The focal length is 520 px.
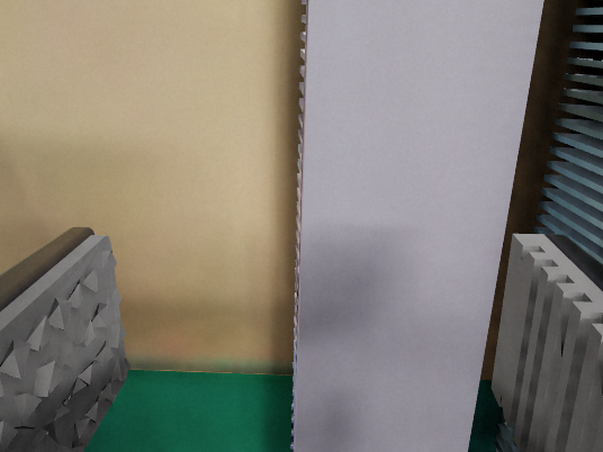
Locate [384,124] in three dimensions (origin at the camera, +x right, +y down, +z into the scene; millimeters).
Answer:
(16, -20, 101)

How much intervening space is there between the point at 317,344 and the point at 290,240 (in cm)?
2.5

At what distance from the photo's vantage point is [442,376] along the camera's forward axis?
12.4 cm

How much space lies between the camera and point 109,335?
7.1 centimetres

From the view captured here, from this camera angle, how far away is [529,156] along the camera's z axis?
12.1 cm

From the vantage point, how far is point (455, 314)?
11.8 cm

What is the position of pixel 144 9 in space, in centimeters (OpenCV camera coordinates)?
(-3.1, -4.2, 10.3)

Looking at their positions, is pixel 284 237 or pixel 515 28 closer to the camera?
pixel 515 28

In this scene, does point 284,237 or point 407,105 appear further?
point 284,237

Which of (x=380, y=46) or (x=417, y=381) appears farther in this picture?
(x=417, y=381)

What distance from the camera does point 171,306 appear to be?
0.127m

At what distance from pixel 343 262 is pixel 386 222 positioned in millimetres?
12

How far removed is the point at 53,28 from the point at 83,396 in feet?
0.243

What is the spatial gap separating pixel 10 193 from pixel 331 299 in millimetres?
72

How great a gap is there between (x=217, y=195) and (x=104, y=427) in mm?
72

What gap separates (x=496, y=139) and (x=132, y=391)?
0.355ft

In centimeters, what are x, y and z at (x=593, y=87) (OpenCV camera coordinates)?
(6.7, -3.2, 11.6)

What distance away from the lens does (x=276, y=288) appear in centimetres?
12.7

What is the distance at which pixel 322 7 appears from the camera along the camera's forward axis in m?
0.092

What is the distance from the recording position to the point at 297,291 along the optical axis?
122 mm

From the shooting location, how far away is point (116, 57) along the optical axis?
106 millimetres
